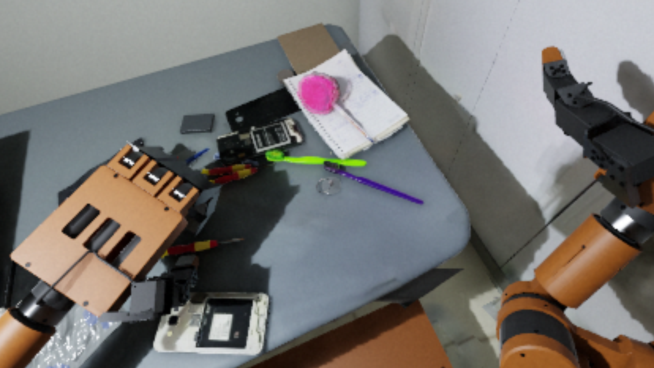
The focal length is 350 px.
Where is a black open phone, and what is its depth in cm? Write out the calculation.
Location: (242, 142)
Opposite edges: (218, 152), (299, 130)
Apparent span = sqrt((299 - 218)^2 + (152 - 130)^2) = 84 px
Actual span: about 15.2 cm
Distance = focal length * actual span / apparent span = 350 * 15.2 / 84 = 63.3 cm
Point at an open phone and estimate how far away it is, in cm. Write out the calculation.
Location: (201, 322)
Opposite edges: (159, 321), (266, 324)
Apparent span = sqrt((266 - 159)^2 + (324 - 321)^2) = 107 px
Actual span: about 14.6 cm
Distance = focal length * actual span / apparent span = 350 * 14.6 / 107 = 47.8 cm
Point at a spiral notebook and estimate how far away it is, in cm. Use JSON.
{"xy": [372, 108], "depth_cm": 66.9}
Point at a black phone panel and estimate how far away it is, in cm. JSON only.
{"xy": [264, 106], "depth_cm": 70.9}
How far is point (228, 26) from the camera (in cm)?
135.8
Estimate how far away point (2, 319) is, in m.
0.335
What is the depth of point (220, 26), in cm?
134.5
